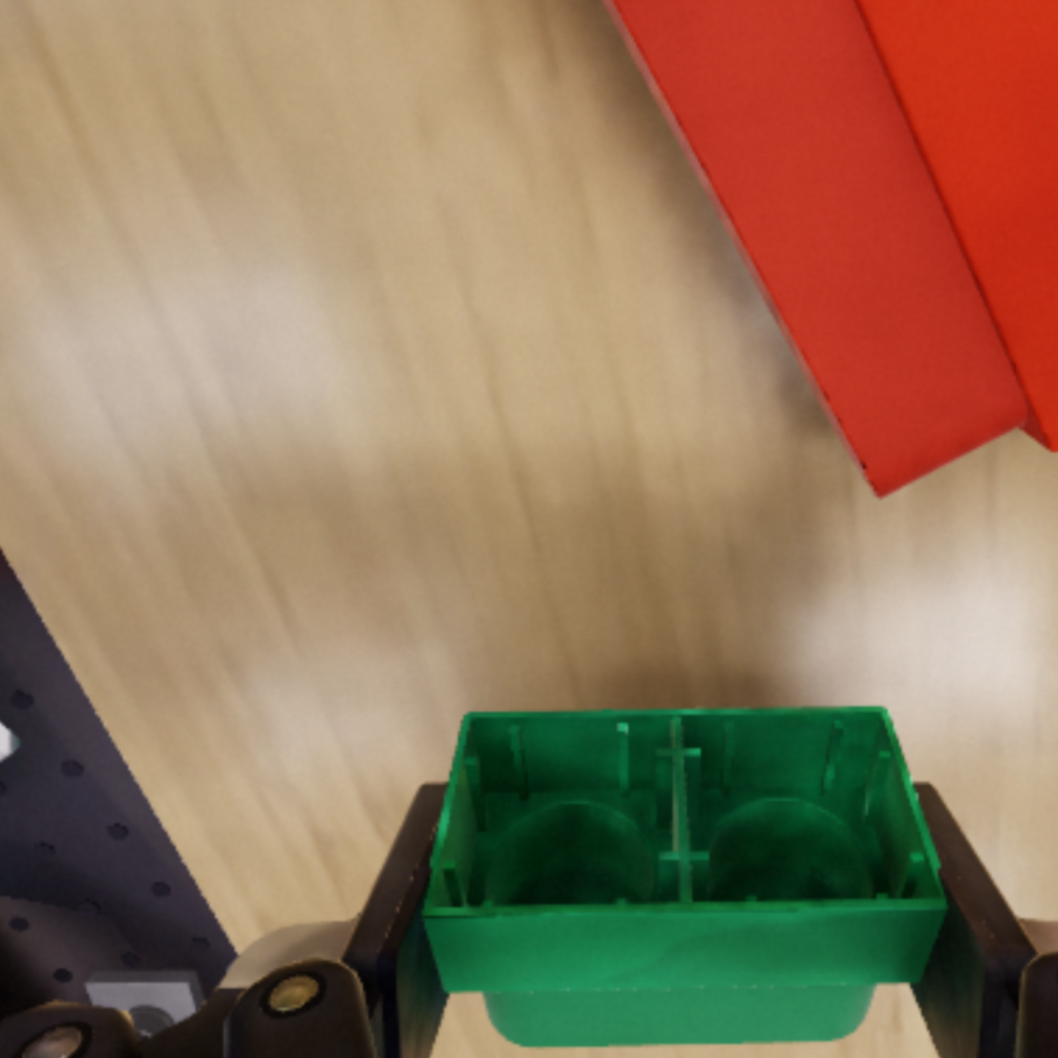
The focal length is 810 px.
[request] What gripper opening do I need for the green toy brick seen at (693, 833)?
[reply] about 6.4 centimeters
